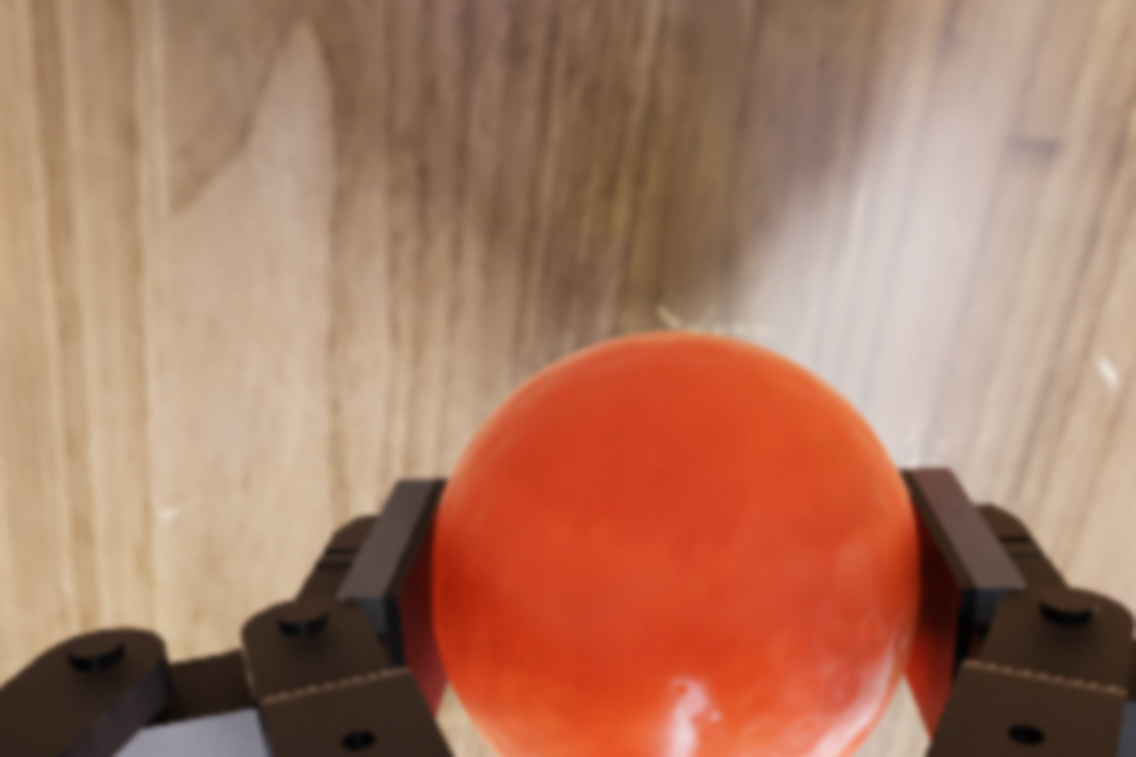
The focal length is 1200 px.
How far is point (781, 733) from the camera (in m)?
0.118
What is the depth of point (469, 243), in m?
0.204
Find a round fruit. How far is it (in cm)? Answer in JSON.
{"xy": [743, 507], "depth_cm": 11.8}
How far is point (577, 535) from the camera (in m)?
0.119
